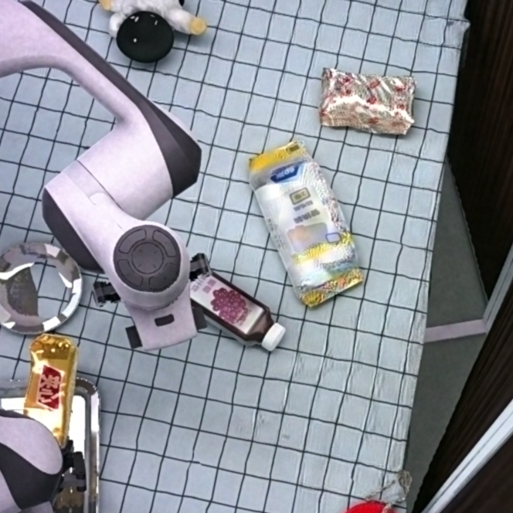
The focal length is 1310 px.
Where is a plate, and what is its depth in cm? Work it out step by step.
Pixel: (15, 283)
Edge pixels: (39, 242), (39, 333)
Size in the image = 333 - 242 = 91 px
True size ≈ 13.2 cm
Depth = focal length × true size / size in the image = 1310 × 13.2 / 91 = 190.0 cm
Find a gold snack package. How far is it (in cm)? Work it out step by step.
Pixel: (43, 383)
Edge pixels: (27, 386), (74, 392)
Size in the image = √((74 - 27)² + (392 - 386)²) = 47 px
True size ≈ 6.0 cm
Depth = focal length × true size / size in the image = 1310 × 6.0 / 47 = 167.2 cm
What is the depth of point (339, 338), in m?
1.815
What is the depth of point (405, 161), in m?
1.899
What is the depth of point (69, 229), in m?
1.366
